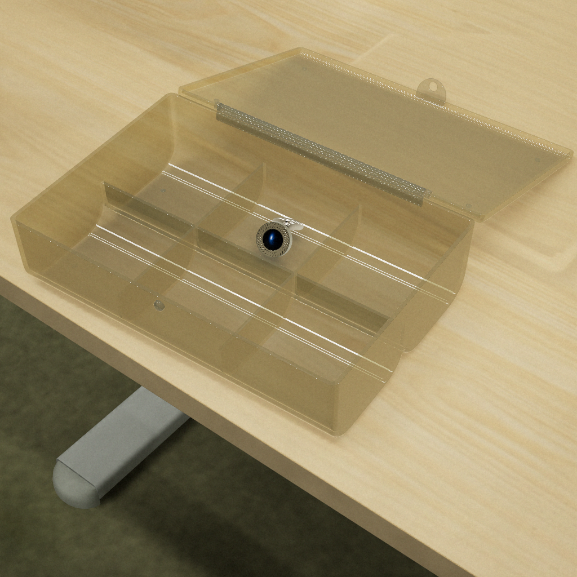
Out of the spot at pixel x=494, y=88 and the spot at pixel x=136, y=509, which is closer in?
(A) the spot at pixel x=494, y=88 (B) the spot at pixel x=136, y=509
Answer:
A
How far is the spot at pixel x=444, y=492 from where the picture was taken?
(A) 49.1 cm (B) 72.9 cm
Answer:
A
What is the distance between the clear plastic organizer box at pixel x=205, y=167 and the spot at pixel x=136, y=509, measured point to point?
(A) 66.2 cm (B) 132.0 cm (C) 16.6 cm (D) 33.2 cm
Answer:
A
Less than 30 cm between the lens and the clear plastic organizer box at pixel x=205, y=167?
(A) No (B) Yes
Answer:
A
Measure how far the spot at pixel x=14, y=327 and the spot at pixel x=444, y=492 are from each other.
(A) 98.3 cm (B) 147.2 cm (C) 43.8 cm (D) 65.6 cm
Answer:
A
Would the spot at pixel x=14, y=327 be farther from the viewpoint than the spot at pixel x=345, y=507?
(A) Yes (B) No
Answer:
A
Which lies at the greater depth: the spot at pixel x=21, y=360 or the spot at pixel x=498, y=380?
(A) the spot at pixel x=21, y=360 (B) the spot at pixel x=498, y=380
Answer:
A
